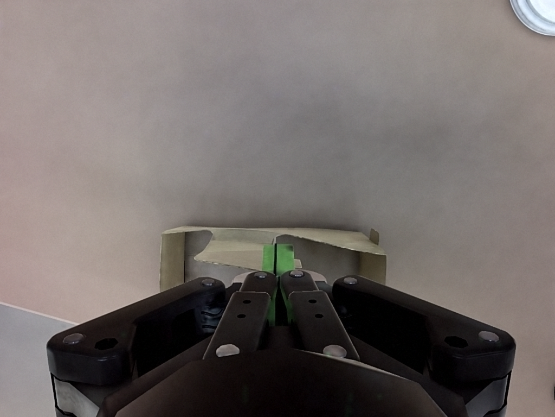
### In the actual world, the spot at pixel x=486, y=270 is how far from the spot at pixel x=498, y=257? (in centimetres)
1.7 cm

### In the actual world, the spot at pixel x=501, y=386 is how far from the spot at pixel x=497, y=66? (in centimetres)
35.4 cm

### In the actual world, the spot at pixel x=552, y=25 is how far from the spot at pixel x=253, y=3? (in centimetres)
25.5 cm

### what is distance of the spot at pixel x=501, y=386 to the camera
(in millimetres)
115 mm

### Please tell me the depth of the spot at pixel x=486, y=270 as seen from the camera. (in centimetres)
43.9 cm

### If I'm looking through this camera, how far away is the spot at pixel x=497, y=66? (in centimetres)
39.3 cm

